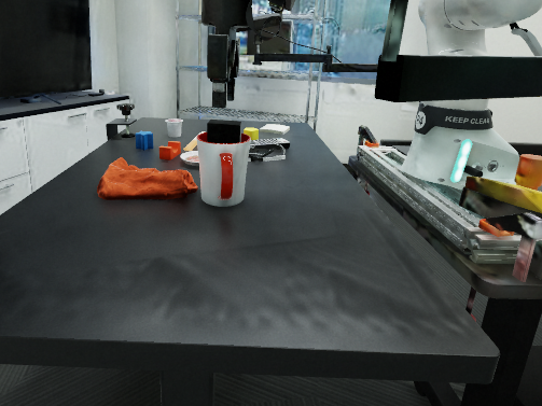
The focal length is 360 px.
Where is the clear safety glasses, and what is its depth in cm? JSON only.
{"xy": [262, 147], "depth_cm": 87.6}
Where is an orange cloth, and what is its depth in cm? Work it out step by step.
Pixel: (151, 185)
Edge pixels: (101, 178), (192, 178)
Apparent size = 192 - 101 = 91 px
Actual size ≈ 16.0 cm
Distance = focal length * actual size / apparent size = 360 * 16.0 / 91 = 63.3 cm
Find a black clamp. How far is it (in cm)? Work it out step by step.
Pixel: (111, 133)
Edge pixels: (110, 122), (136, 119)
Apparent size = sqrt((136 - 110)^2 + (122 - 119)^2) = 26 px
Actual size ≈ 7.2 cm
Distance = focal length * actual size / apparent size = 360 * 7.2 / 26 = 99.7 cm
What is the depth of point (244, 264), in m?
0.43
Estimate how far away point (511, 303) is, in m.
0.80
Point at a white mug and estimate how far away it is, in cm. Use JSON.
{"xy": [228, 169], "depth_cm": 52.8}
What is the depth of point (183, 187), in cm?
60.4
